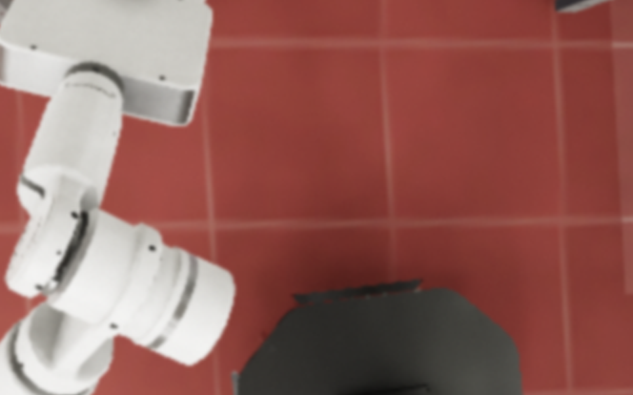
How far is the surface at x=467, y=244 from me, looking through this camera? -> Close to 1.87 metres.
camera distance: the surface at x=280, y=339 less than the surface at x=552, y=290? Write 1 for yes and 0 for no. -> 1
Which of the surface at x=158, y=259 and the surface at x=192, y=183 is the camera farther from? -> The surface at x=192, y=183, it's more distant.
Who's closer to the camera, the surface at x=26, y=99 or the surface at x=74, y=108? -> Pretty sure it's the surface at x=74, y=108.
